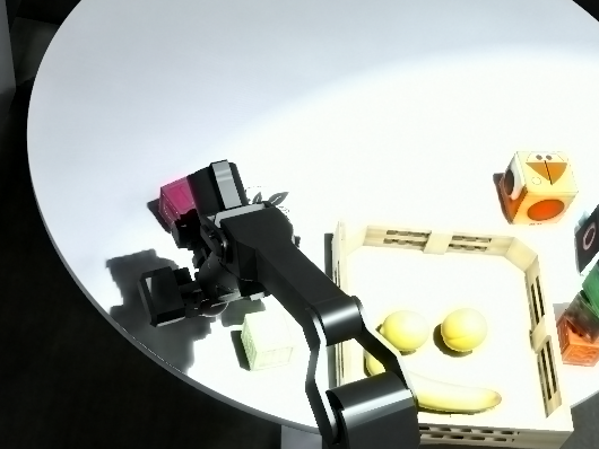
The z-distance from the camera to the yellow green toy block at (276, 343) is 126 centimeters.
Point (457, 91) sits 164 centimeters from the camera.
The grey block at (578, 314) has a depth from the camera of 132 centimeters.
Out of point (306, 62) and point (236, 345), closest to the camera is point (236, 345).
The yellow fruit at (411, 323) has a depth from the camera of 131 centimeters.
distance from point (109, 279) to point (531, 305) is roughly 56 centimeters
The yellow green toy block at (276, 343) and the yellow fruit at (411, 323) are 17 centimeters apart.
